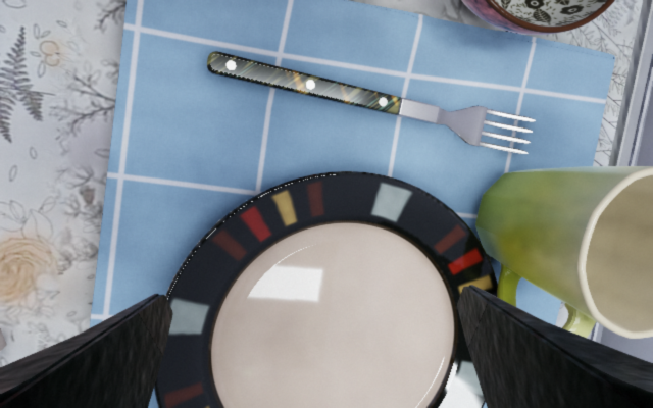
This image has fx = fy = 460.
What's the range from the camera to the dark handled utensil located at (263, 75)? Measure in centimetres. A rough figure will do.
Approximately 26 centimeters

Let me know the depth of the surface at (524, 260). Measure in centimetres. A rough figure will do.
Approximately 26 centimeters

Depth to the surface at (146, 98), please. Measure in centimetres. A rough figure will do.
Approximately 26 centimeters

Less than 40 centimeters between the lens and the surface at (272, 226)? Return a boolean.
True

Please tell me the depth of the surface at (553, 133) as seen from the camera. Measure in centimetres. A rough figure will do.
Approximately 32 centimeters

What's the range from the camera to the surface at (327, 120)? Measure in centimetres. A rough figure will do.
Approximately 28 centimeters

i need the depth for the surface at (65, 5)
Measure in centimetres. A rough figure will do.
Approximately 25 centimeters

